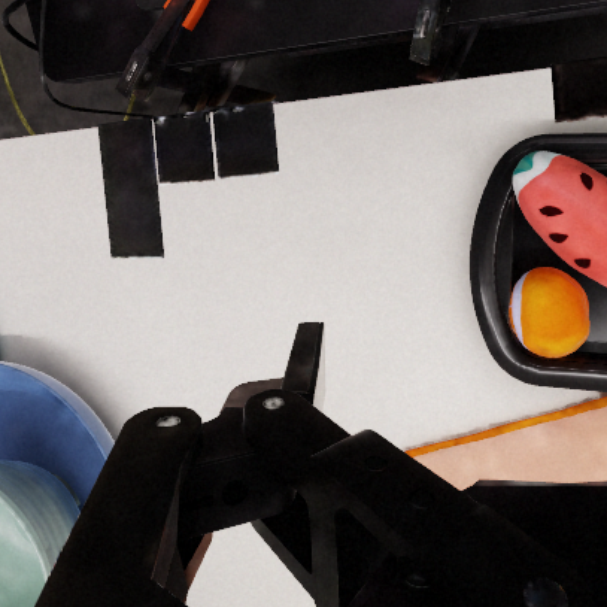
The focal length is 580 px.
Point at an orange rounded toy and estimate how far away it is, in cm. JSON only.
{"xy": [545, 325], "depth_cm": 33.2}
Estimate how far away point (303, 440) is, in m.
0.097
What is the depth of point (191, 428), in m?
0.103
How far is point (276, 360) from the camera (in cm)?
43.9
